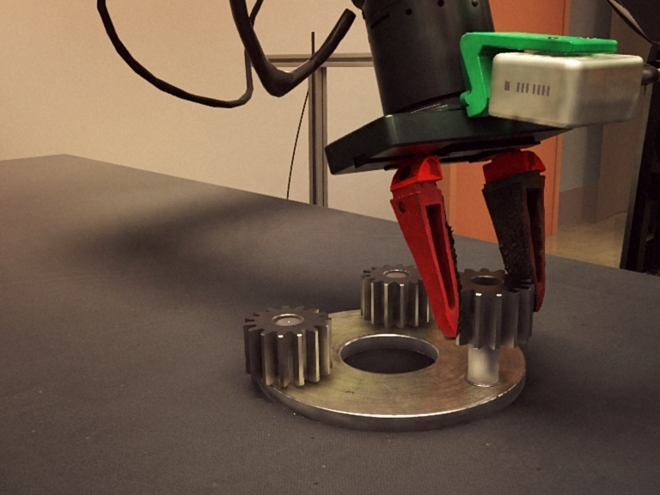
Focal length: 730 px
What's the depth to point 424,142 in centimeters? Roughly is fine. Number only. 29
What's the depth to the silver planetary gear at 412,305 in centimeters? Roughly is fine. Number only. 41
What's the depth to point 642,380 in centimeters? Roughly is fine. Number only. 36
